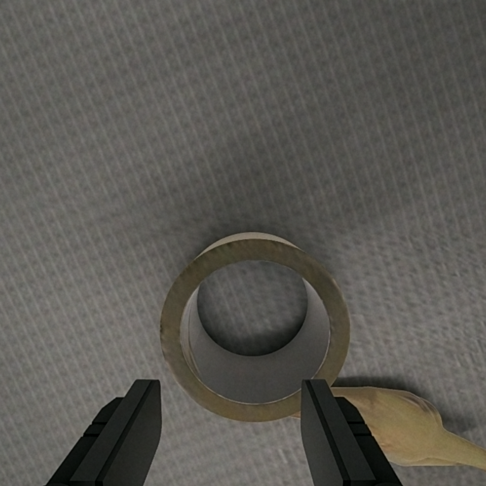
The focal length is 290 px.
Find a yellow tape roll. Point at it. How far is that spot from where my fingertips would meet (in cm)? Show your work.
Where the fingertips would meet: pixel (230, 414), depth: about 9.0 cm
Yellow tape roll: pixel (278, 380), depth: about 17.0 cm
Forward = object depth - fingertip depth = 17.0 - 9.0 = 8.0 cm
Right of the fingertips: about 2.5 cm
Down from the fingertips: about 2.7 cm
Distance = sqrt(forward^2 + right^2 + down^2) = sqrt(8.0^2 + 2.5^2 + 2.7^2) = 8.8 cm
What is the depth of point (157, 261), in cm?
19.8
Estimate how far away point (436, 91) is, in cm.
18.5
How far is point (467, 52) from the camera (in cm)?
18.2
